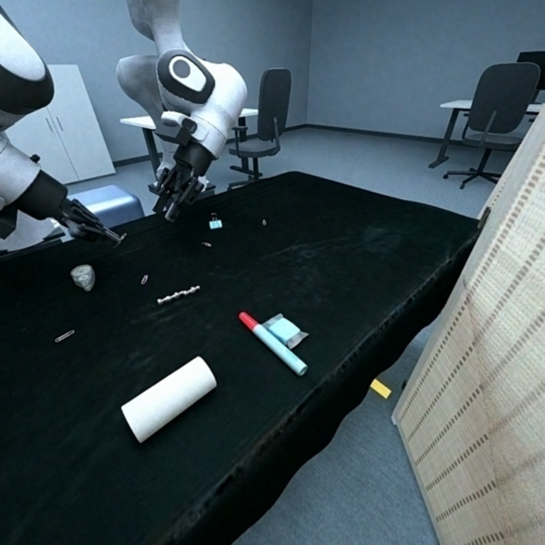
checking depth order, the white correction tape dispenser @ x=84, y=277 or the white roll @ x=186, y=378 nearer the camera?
The white roll
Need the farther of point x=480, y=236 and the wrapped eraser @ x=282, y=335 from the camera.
Point x=480, y=236
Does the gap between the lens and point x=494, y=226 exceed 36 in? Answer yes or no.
No
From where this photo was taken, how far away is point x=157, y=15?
22.5 in
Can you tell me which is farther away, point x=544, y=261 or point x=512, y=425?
Point x=512, y=425
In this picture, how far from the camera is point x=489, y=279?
21.3 in
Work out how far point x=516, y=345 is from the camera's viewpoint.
19.3 in
